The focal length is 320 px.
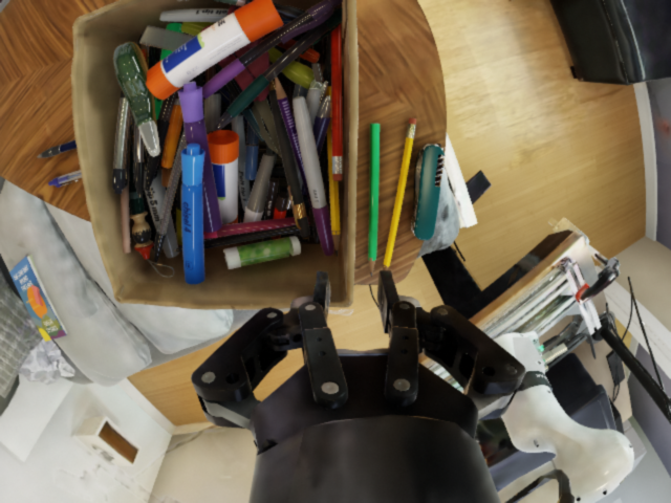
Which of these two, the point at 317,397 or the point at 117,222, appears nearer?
the point at 317,397

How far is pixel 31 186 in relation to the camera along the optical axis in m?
0.288

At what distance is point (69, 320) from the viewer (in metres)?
0.629

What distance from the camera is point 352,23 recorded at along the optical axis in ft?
0.500

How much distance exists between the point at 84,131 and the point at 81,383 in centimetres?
174.7

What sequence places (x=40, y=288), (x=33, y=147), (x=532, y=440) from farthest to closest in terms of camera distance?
(x=40, y=288) → (x=532, y=440) → (x=33, y=147)

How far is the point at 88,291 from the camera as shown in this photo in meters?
0.667

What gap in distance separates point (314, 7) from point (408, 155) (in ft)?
0.505

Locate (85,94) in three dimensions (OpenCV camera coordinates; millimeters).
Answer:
(-184, -115, 169)

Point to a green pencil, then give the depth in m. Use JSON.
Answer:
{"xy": [372, 243], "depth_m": 0.319}

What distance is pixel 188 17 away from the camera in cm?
17.6

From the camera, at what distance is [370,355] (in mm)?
130

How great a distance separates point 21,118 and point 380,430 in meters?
0.498

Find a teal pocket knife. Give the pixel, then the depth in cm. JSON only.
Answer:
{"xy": [428, 157], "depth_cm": 27.1}

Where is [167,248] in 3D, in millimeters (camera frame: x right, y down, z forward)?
(-153, -2, 268)

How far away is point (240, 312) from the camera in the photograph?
3.029 ft

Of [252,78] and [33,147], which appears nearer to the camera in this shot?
[252,78]

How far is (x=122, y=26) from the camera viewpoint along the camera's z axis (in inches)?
6.94

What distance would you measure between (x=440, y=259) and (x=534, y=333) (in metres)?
0.406
